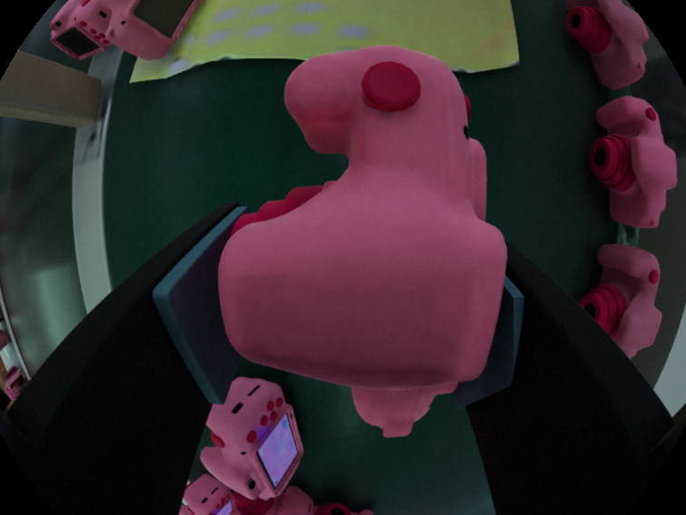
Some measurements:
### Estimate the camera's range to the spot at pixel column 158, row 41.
It's roughly 8.7 cm from the lens.

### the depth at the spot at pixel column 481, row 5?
The spot at pixel column 481, row 5 sits about 9.1 cm away.

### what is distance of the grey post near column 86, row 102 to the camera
Estimated at 9.6 cm.

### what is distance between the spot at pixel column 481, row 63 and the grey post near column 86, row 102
It's about 25.1 cm.

